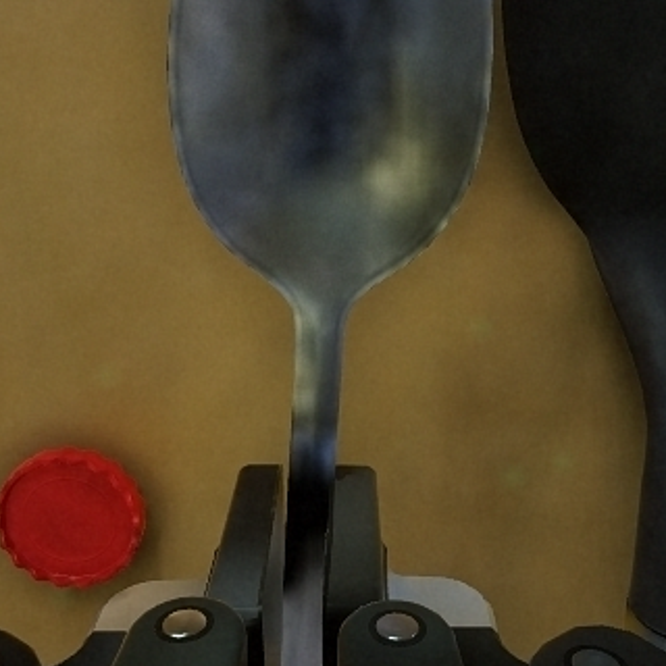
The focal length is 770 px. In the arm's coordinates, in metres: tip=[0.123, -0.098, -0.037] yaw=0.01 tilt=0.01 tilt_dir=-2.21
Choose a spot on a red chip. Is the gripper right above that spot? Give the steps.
Red chip: pixel (40, 504)
Where the gripper would land: (317, 410)
Gap right in the picture: about -0.061 m
Gap up in the picture: about -0.019 m
Picture right, in the arm's axes = (cos(yaw), sin(yaw)) = (cos(0.01), sin(0.01)) = (1.000, 0.010)
Picture up, in the arm's axes = (-sin(yaw), cos(yaw)) = (-0.010, 1.000)
Move = gap right * picture right + gap up * picture up = -0.061 * (1.000, 0.010) + (-0.019) * (-0.010, 1.000) = (-0.061, -0.020) m
Target = tip + move = (0.123, -0.098) + (-0.061, -0.020) = (0.062, -0.118) m
Distance to move = sqrt((-0.061)^2 + (-0.020)^2) = 0.064 m
Lined up (within 0.02 m)? 0.064 >= 0.02, so no
